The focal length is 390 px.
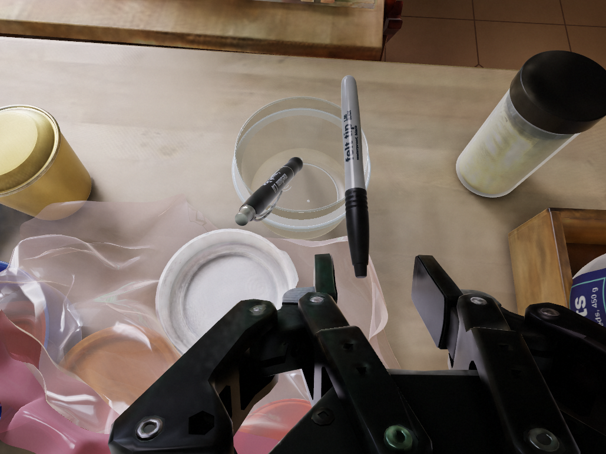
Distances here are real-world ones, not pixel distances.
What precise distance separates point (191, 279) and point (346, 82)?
6.93 inches

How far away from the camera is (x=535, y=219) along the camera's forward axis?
26.7 centimetres

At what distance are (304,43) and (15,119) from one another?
0.985ft

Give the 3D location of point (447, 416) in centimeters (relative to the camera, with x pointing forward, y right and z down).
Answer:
(8.3, 3.0, 4.0)

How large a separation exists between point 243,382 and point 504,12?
77.17 inches

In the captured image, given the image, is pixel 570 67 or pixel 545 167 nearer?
pixel 570 67

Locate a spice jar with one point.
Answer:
(484, 167)

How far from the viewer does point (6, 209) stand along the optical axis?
30.6cm

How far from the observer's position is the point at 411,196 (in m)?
0.314

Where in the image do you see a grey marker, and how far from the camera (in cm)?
(354, 158), 23.2 cm

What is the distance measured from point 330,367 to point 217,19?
0.464 meters

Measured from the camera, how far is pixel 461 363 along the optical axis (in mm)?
112

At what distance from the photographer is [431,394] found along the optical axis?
0.089 m

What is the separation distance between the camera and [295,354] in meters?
0.122

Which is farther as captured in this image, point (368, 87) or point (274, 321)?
point (368, 87)

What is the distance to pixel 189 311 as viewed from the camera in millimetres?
275

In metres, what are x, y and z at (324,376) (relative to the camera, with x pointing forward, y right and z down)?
(0.100, 0.005, 0.039)

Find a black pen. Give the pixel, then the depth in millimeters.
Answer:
[266,194], 214 millimeters

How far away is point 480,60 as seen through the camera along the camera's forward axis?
60.16 inches

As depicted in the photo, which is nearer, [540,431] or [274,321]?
[540,431]
